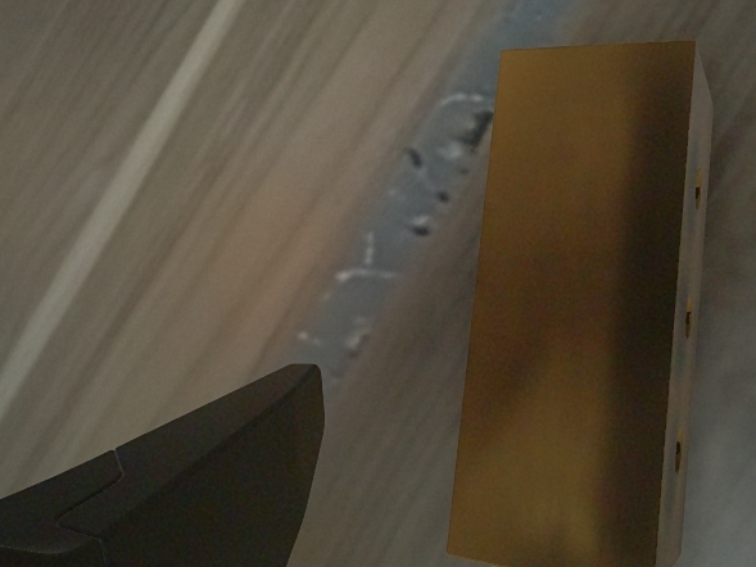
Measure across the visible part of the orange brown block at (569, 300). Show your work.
True size ≈ 4.9 cm
Endpoints: (473, 293), (699, 310)
Size in pixels = sqrt((699 - 473)^2 + (310 - 293)^2) = 227 px
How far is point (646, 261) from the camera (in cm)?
14.3
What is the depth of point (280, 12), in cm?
23.9
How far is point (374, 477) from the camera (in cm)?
20.2
